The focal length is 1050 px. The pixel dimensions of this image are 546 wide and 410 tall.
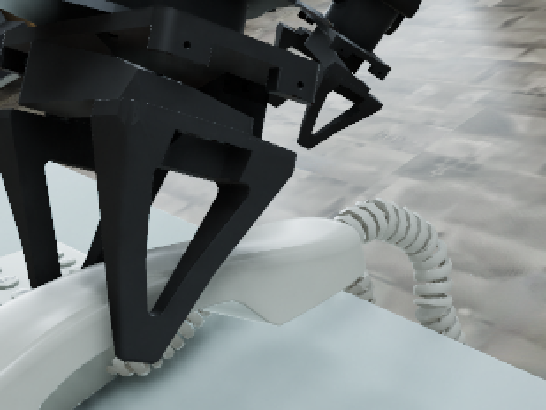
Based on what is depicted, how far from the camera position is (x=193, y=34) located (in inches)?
11.80

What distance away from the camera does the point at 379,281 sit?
2.00 metres

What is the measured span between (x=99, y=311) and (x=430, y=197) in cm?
194.0

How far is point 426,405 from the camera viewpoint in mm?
373

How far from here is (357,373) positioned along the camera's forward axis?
407mm

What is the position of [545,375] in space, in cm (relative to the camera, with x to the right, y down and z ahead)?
(40.5, 25.3, 157.4)

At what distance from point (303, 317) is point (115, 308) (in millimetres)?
156

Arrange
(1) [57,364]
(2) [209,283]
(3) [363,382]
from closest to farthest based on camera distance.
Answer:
1. (1) [57,364]
2. (2) [209,283]
3. (3) [363,382]

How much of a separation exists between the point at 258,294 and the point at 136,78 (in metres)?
0.10

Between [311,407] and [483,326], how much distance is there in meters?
1.39

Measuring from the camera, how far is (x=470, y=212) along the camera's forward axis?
2.09 metres

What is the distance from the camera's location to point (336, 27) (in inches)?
36.72

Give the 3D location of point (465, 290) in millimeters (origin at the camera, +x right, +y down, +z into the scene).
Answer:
(339, 150, 1857)

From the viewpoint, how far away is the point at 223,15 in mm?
335

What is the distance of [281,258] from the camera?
36.0 centimetres

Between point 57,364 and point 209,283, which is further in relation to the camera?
point 209,283

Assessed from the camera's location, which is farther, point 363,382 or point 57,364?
point 363,382

